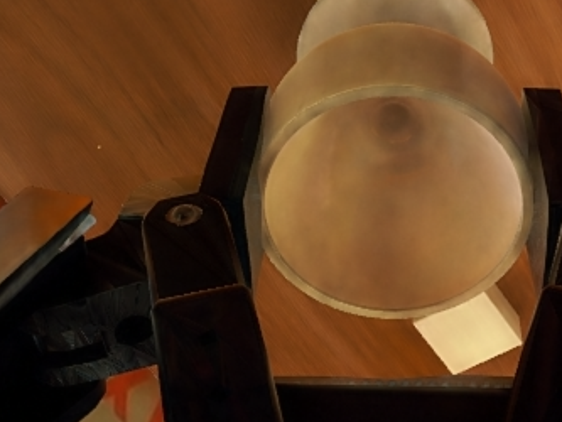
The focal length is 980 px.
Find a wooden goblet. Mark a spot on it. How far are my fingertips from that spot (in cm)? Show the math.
Where the fingertips would meet: at (395, 126), depth ≈ 18.4 cm
Wooden goblet: at (350, 161), depth ≈ 18.5 cm
Forward = object depth - fingertip depth = 18.5 - 18.4 = 0.1 cm
Right of the fingertips ≈ -0.8 cm
Down from the fingertips ≈ 0.7 cm
Straight-line distance = √(forward² + right² + down²) = √(0.1² + (-0.8)² + 0.7²) = 1.1 cm
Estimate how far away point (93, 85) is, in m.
0.320
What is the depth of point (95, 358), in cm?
13.6
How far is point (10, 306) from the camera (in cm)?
12.0
